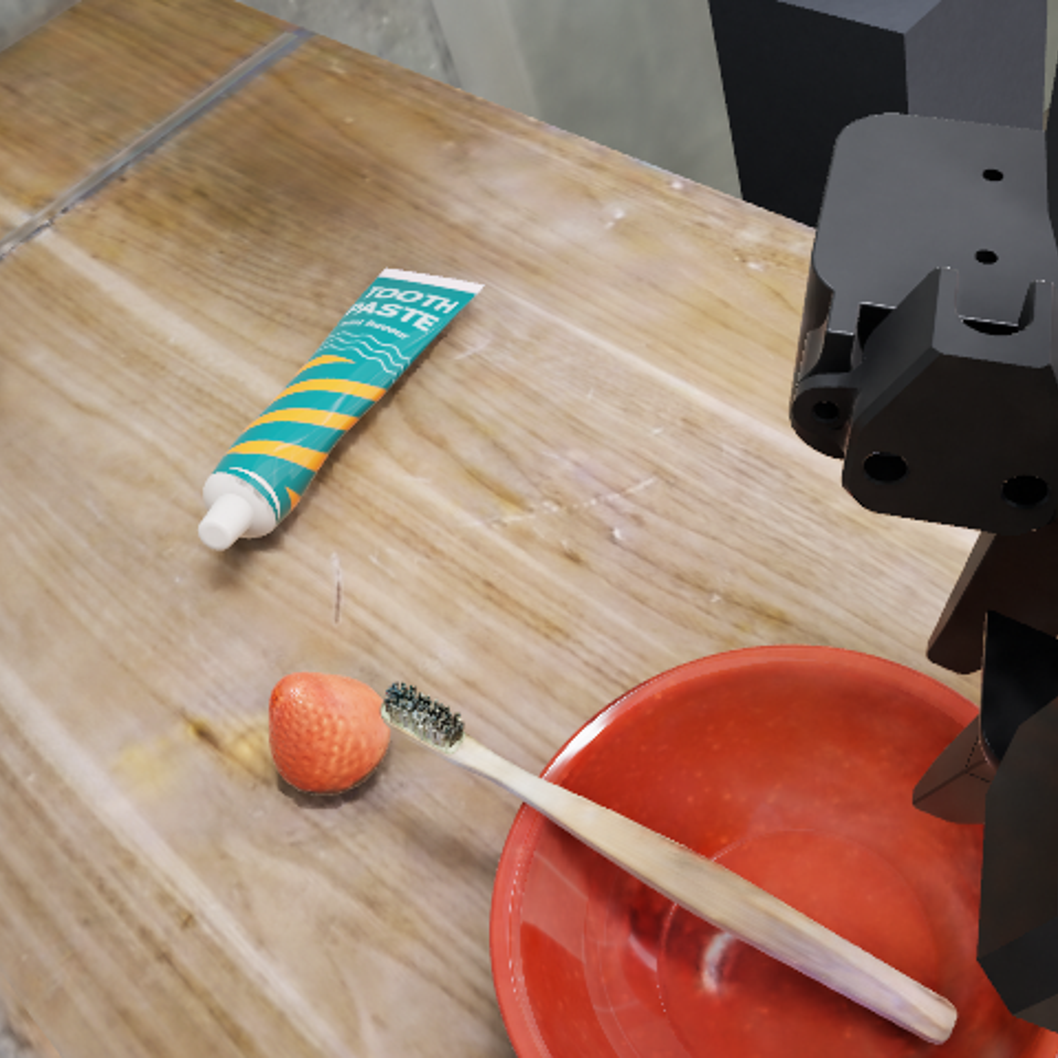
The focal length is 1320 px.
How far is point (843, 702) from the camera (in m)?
0.411
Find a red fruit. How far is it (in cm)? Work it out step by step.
Location: (305, 713)
Endpoints: (329, 674), (329, 795)
Size in the image = 795 − 674 = 121 px
True size ≈ 4.4 cm
Distance = focal length × true size ÷ size in the image = 1320 × 4.4 ÷ 121 = 48.0 cm
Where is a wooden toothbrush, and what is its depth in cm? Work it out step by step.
Location: (717, 898)
Endpoints: (383, 700), (951, 1032)
Size in the image = √((951 − 383)² + (1032 − 700)²) = 658 px
True size ≈ 18.7 cm
Distance = focal length × true size ÷ size in the image = 1320 × 18.7 ÷ 658 = 37.5 cm
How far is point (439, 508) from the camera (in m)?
0.563
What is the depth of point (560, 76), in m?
1.300
